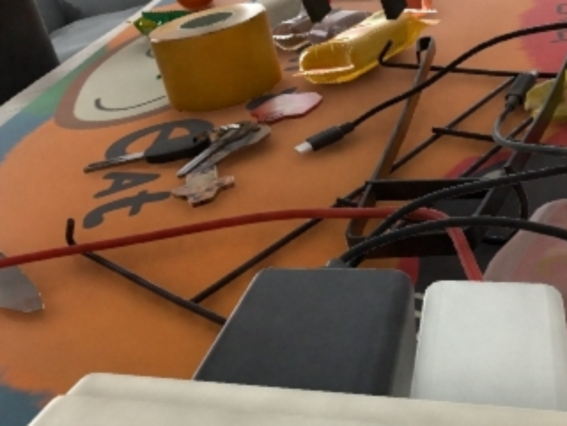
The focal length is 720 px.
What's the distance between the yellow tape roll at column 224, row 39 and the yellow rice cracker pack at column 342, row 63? Somewhere around 7.2 cm.
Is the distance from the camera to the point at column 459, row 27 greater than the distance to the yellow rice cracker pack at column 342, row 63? Yes
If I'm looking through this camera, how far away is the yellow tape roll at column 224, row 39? Estimated at 43.2 cm.
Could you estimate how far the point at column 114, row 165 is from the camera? I'd say 40.0 cm.
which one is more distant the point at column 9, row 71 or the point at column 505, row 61 The point at column 9, row 71 is further.
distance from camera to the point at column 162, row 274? Somewhere near 28.3 cm.
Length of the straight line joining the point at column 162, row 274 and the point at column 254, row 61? ~20.2 cm
